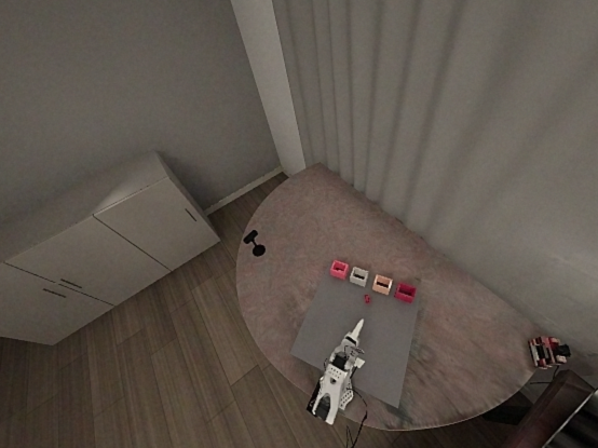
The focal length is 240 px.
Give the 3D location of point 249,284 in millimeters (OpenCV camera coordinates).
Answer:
(-209, 268, 1057)

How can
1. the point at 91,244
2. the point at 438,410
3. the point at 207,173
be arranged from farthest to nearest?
1. the point at 207,173
2. the point at 91,244
3. the point at 438,410

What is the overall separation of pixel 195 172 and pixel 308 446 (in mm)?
2067

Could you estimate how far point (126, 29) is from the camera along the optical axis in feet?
4.57

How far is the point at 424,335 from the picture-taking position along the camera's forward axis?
0.81m

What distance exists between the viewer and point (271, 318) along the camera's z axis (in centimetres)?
94.8

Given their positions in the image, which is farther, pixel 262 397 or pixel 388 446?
pixel 262 397

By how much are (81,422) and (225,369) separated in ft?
3.04

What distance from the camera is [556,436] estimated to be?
543 millimetres

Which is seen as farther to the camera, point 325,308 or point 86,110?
point 86,110

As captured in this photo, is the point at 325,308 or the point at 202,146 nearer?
the point at 325,308

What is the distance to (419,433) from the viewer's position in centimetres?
119.2

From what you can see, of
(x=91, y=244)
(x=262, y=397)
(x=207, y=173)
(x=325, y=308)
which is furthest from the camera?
(x=207, y=173)

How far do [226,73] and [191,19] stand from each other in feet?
1.11

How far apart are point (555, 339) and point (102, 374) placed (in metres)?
2.44

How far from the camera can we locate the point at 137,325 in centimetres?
186.9

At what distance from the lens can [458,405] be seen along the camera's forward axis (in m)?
0.68

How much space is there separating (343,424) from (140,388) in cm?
131.4

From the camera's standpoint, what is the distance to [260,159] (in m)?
2.40

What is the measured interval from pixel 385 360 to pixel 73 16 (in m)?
2.12

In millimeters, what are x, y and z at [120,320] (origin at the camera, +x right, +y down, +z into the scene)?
(-1379, 753, 1925)

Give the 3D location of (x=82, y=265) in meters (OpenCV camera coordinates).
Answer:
(-1.380, 0.268, 1.607)

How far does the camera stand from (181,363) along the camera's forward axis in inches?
64.56
